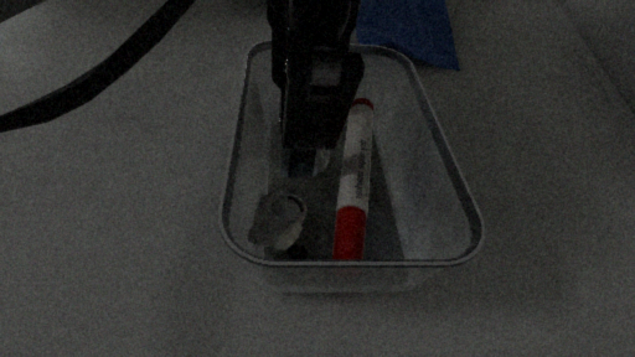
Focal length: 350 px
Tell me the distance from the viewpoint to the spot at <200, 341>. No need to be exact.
about 0.16 meters
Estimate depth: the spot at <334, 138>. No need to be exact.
about 0.16 meters
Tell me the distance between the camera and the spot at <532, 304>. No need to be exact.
about 0.18 meters
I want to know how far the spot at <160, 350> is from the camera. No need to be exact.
about 0.15 meters
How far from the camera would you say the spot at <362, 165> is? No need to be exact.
about 0.21 meters
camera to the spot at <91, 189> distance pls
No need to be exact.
about 0.20 meters
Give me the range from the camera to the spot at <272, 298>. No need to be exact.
about 0.17 meters
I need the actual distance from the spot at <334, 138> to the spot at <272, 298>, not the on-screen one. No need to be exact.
about 0.08 meters
